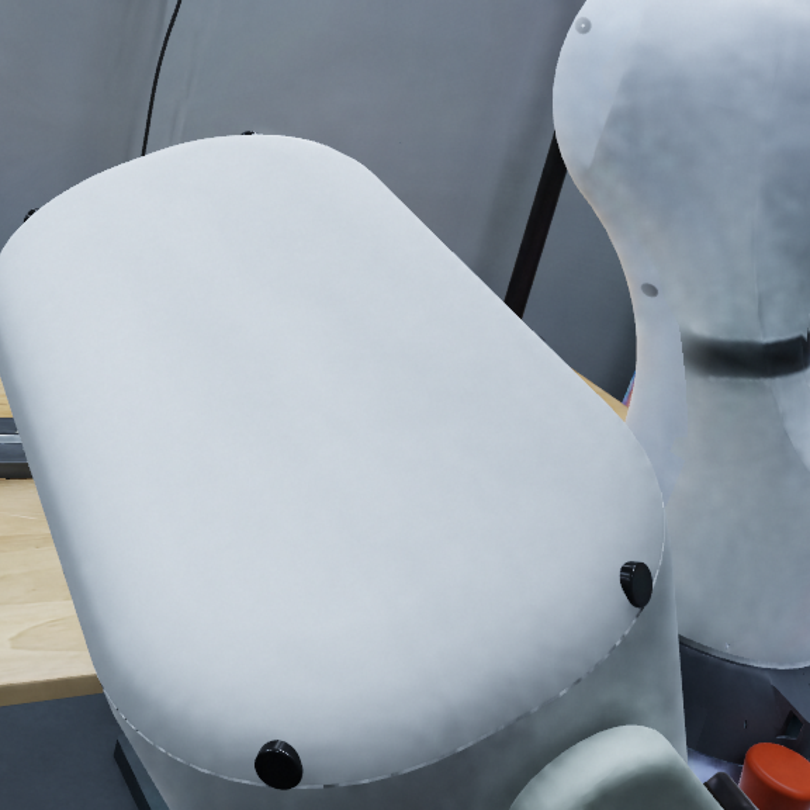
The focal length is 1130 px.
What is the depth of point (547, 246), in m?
1.593
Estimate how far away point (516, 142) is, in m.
1.494
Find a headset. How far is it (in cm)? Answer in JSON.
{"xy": [376, 613], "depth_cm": 15.5}
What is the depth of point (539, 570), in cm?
15.8
